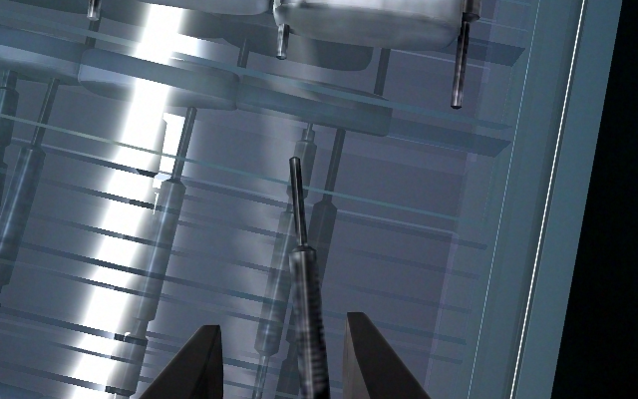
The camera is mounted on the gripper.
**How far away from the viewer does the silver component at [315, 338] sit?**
around 13.0 centimetres

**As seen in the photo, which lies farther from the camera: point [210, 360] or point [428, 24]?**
point [428, 24]

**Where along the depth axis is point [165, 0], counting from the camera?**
around 14.2 centimetres

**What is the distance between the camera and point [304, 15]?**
around 13.3 centimetres

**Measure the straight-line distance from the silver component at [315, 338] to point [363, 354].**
around 3.9 centimetres

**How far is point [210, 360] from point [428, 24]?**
around 7.4 centimetres

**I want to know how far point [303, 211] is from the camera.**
around 13.5 centimetres

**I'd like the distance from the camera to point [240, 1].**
around 13.7 centimetres

